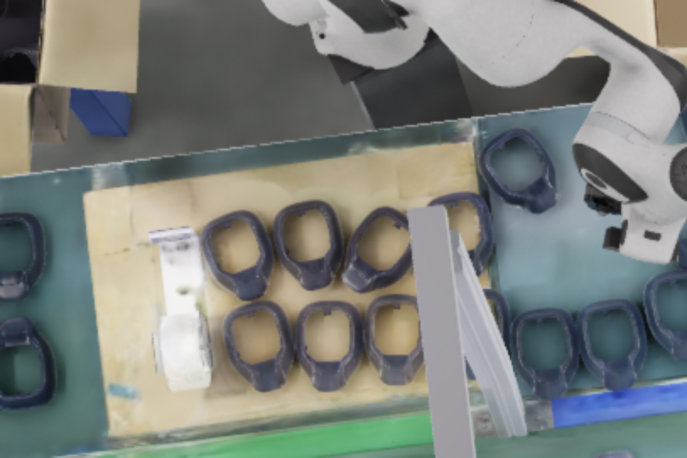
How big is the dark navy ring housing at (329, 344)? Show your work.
True span ≈ 11.9 cm
Opposite edges: (329, 301), (329, 392)
Span in pixels = 392 − 301 = 91 px
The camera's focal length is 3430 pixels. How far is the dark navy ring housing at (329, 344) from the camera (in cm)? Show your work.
Depth = focal length × true span ÷ span in pixels = 3430 × 11.9 ÷ 91 = 448.5 cm
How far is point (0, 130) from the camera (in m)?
4.635
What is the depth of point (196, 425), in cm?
452.0
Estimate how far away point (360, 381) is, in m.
4.521
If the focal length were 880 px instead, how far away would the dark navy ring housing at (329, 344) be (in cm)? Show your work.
Depth = focal length × true span ÷ span in pixels = 880 × 11.9 ÷ 91 = 115.1 cm
